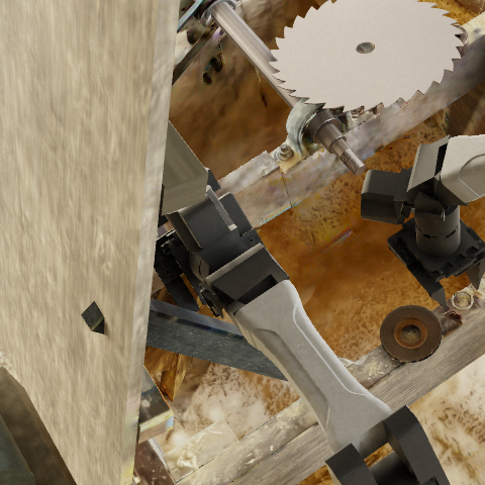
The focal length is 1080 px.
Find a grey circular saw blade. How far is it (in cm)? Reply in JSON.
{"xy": [340, 28], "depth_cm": 175.4}
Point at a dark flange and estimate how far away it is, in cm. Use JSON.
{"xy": [421, 323], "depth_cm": 149.9}
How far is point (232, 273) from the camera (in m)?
1.086
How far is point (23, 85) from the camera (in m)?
1.075
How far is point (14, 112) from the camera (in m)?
1.133
